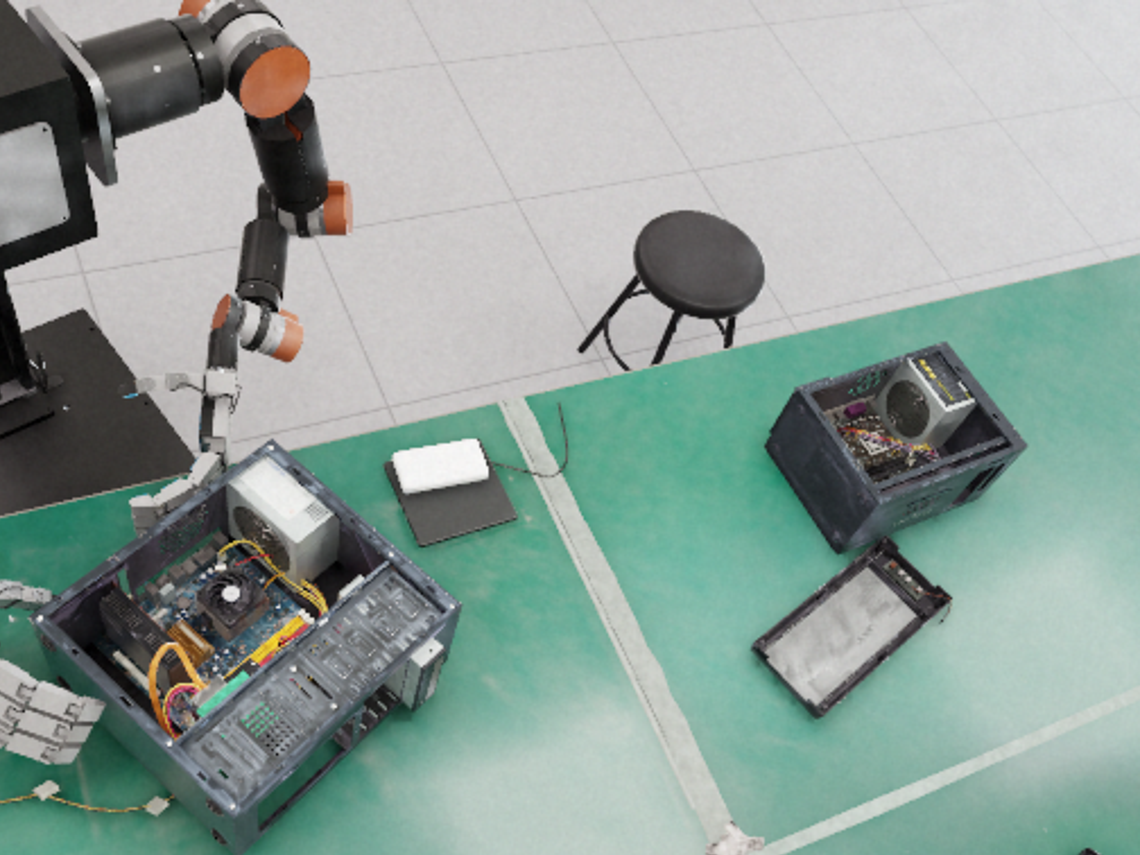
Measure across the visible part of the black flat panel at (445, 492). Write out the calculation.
True span ≈ 17.1 cm
Opposite edges: (400, 506), (498, 477)
Span in pixels = √((498 − 400)² + (506 − 477)²) = 102 px
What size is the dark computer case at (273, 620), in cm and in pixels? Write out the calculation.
True span ≈ 43.8 cm
Opposite edges: (123, 746), (379, 533)
Span in pixels = √((379 − 123)² + (746 − 533)²) = 333 px
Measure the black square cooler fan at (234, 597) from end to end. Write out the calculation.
True span ≈ 8.8 cm
Opposite edges: (207, 626), (251, 581)
Span in pixels = √((251 − 207)² + (626 − 581)²) = 63 px
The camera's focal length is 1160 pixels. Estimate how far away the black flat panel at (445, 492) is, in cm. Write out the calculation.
Depth = focal length × true span / span in pixels = 1160 × 17.1 / 102 = 194.5 cm
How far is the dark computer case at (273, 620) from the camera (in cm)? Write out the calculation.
Depth = focal length × true span / span in pixels = 1160 × 43.8 / 333 = 152.6 cm
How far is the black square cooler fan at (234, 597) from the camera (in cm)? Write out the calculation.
Depth = focal length × true span / span in pixels = 1160 × 8.8 / 63 = 162.0 cm
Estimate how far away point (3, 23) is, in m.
1.498
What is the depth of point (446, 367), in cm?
298.8
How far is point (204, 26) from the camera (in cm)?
166.4
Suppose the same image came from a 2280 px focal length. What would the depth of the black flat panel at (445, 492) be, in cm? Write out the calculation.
Depth = focal length × true span / span in pixels = 2280 × 17.1 / 102 = 382.2 cm
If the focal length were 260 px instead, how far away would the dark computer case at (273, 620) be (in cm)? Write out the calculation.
Depth = focal length × true span / span in pixels = 260 × 43.8 / 333 = 34.2 cm
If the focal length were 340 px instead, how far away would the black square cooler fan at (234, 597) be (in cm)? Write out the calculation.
Depth = focal length × true span / span in pixels = 340 × 8.8 / 63 = 47.5 cm
